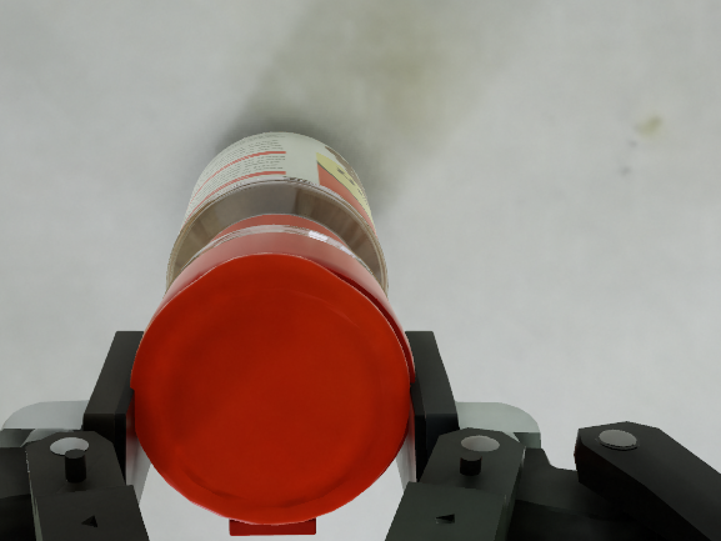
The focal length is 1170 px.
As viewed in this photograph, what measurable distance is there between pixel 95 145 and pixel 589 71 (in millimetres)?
120

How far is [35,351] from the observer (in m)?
0.312

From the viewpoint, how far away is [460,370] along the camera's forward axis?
318 millimetres

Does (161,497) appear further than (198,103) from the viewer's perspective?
Yes

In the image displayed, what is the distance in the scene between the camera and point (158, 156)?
28.4cm

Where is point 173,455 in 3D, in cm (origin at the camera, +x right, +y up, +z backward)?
(-2.9, -2.9, -18.4)

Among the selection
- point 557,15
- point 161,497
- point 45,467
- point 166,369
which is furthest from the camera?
point 161,497

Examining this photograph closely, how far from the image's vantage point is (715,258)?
302 mm

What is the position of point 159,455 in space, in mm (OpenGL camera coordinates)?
(-32, -29, -183)

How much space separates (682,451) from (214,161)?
145 mm

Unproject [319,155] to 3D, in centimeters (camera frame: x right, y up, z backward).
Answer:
(-0.9, 2.6, -26.1)

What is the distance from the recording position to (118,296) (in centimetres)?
30.4

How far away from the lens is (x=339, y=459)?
186 mm

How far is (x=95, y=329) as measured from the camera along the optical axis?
0.308 metres

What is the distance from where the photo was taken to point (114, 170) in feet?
0.936

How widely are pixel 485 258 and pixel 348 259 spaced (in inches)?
4.49

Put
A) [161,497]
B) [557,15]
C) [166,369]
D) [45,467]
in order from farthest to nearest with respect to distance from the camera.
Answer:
1. [161,497]
2. [557,15]
3. [166,369]
4. [45,467]

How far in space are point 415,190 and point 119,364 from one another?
0.120m

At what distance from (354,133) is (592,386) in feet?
0.325

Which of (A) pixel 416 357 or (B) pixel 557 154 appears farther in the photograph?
(B) pixel 557 154

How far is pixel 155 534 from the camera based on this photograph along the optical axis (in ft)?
1.130

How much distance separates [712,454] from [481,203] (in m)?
0.104

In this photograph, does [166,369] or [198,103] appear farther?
[198,103]
